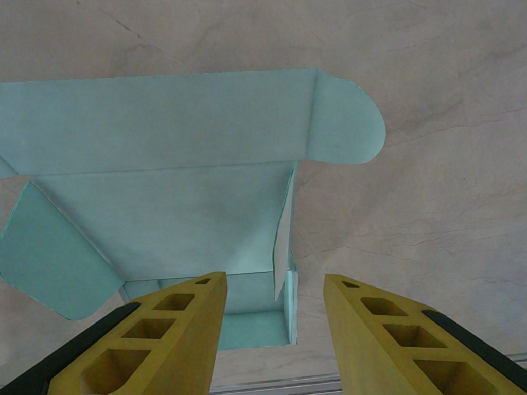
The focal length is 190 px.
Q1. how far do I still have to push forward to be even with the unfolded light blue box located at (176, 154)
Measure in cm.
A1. 2 cm

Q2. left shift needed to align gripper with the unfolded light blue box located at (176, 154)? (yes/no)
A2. yes

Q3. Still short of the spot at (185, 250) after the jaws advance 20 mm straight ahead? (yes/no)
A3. yes

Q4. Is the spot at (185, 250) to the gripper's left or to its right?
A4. left

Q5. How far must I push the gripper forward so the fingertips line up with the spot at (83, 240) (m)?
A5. 0.03 m

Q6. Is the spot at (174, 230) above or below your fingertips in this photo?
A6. above

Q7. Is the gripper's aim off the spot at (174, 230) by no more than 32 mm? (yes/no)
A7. no

